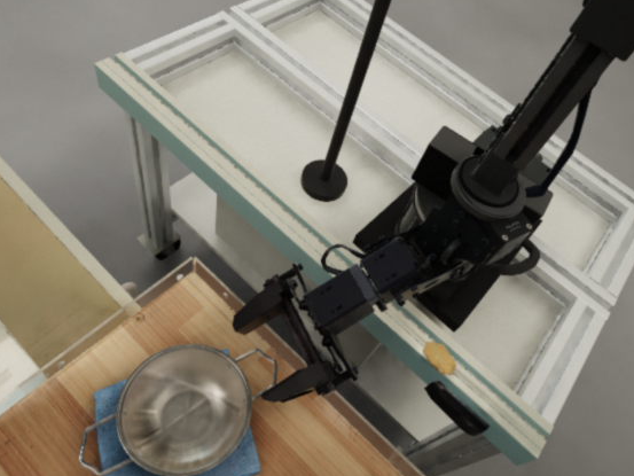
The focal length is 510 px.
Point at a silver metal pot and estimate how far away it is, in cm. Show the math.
Location: (197, 398)
Edges: (131, 374), (229, 455)
Size in pixels = sqrt((229 - 131)^2 + (455 - 374)^2) = 127 px
Physical size ≈ 9.3 cm
Depth = focal length * physical size / size in pixels = 510 * 9.3 / 127 = 37.3 cm
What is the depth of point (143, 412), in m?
0.385
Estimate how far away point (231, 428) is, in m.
0.390
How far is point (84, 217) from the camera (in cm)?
103.2
